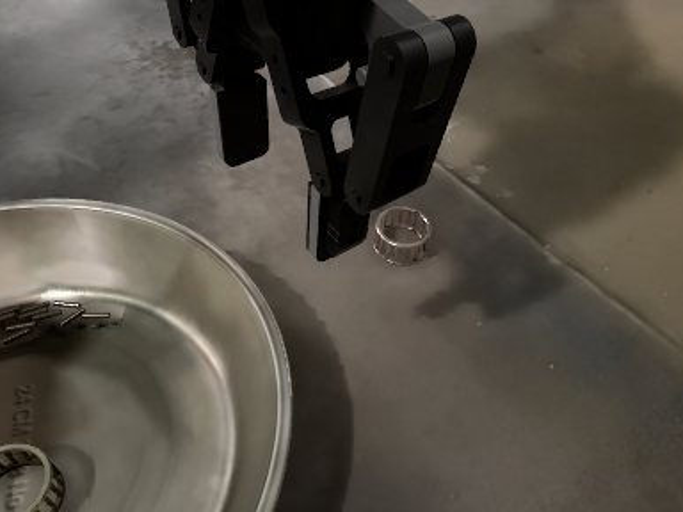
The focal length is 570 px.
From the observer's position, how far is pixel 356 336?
1.013 feet

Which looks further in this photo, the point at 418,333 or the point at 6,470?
the point at 418,333

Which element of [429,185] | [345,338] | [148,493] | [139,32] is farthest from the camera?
[139,32]

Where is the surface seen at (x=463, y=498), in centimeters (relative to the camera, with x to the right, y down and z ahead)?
(5.5, 10.9, 25.5)

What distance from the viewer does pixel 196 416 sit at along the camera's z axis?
0.273 m

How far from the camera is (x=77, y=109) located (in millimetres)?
424

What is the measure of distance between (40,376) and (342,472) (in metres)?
0.148

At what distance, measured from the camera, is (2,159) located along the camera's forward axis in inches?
15.18

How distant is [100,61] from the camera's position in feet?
1.525

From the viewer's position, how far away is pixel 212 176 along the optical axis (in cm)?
38.5

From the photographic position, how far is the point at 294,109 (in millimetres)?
170

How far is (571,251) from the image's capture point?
14.05 inches

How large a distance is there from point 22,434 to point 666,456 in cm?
29.9

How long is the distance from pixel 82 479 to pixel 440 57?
0.224 m

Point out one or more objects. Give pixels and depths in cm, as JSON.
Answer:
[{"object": "needle roller cage ring", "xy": [402, 246], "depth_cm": 32.8}]

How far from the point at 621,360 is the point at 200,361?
8.86 inches

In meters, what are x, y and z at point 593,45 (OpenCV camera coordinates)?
(0.241, -0.202, 0.533)

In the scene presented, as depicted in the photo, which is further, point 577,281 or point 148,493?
point 577,281
